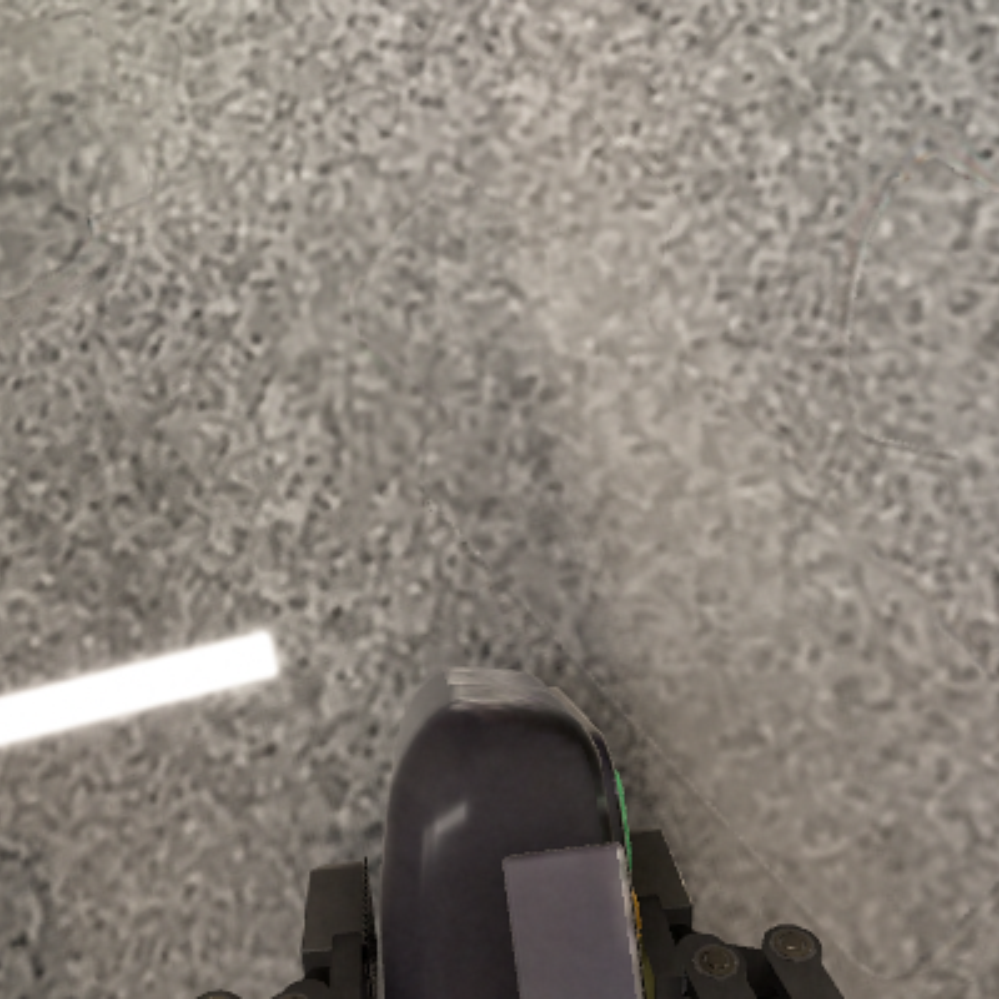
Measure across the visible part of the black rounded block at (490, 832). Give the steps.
Physical size ≈ 3.1 cm
Endpoints: (385, 832), (629, 832)
Size in the image = 629 - 385 = 244 px
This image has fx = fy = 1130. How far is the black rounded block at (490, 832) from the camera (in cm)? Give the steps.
Depth = focal length * physical size / size in the image = 1130 * 3.1 / 244 = 14.4 cm
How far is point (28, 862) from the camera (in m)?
0.228
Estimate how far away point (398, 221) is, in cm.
25.0
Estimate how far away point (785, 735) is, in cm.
23.2
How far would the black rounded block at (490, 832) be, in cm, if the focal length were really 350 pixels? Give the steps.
Depth = focal length * physical size / size in the image = 350 * 3.1 / 244 = 4.4 cm
